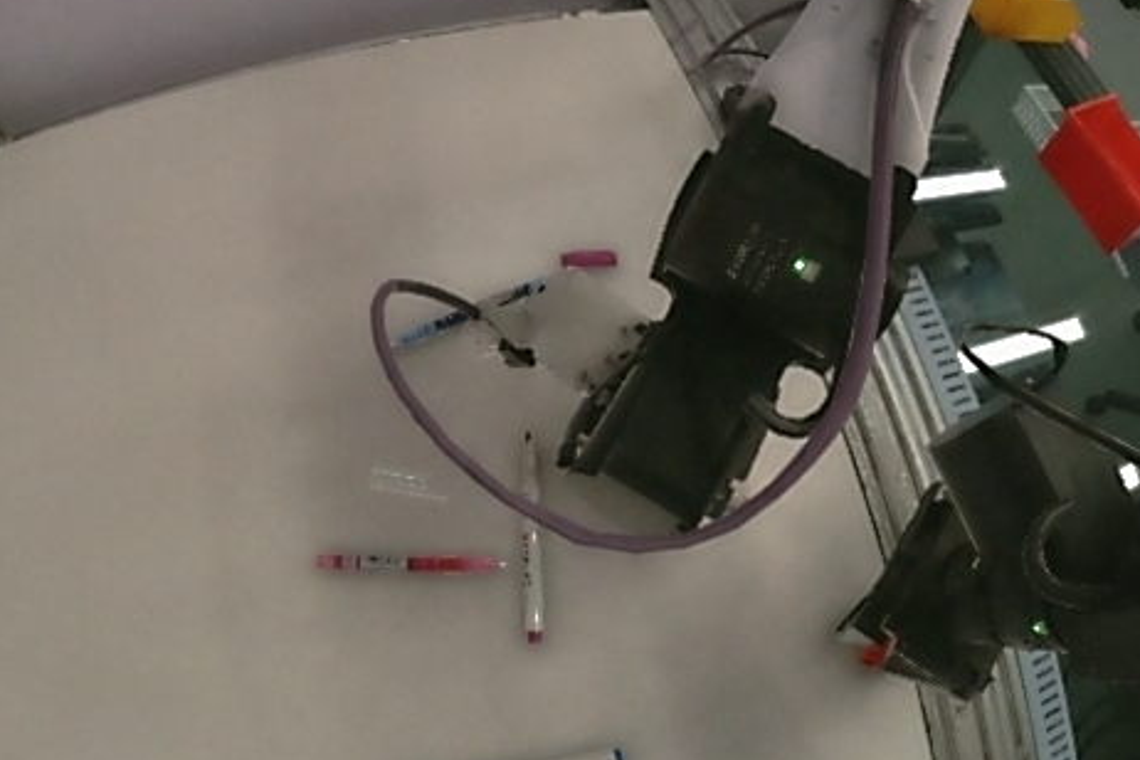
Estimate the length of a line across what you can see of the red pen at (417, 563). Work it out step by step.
Actual size: about 12.2 cm
Endpoints: (315, 563), (507, 563)
Size in the image = 507 - 315 = 192 px
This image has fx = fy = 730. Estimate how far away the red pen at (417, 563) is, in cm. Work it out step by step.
Depth = focal length * actual size / size in the image = 730 * 12.2 / 192 = 46.4 cm
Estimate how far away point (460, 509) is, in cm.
46.5
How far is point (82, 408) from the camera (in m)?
0.506
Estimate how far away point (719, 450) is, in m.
0.244
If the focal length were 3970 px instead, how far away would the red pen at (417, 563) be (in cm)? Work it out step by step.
Depth = focal length * actual size / size in the image = 3970 * 12.2 / 192 = 252.3 cm
